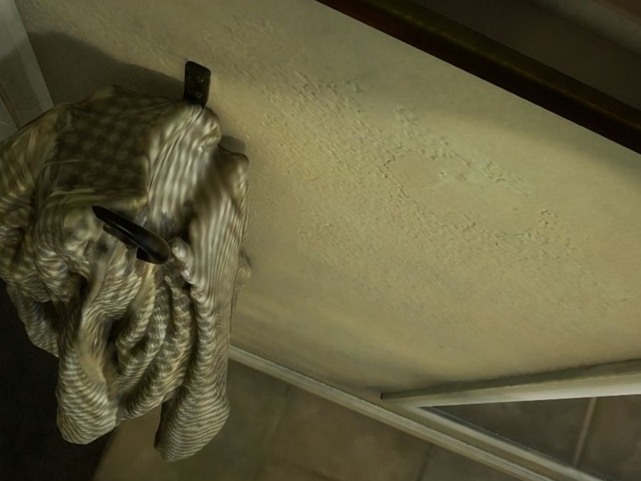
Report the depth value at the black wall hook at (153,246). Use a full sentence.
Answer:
The black wall hook at (153,246) is at a depth of 377 millimeters.
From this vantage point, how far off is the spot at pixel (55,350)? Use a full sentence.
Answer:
In this image, the depth of the spot at pixel (55,350) is roughly 891 millimeters.
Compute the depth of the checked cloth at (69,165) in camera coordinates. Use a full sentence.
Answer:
From where the picture was taken, the checked cloth at (69,165) is about 396 millimeters away.
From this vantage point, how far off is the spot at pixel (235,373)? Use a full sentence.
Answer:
As far as I can tell, the spot at pixel (235,373) is 1649 millimeters from the camera.
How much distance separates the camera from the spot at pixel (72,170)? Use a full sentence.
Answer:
Looking through the camera, the spot at pixel (72,170) is about 394 millimeters away.
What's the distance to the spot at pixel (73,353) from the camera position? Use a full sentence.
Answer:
The distance between the lens and the spot at pixel (73,353) is 492 millimeters.
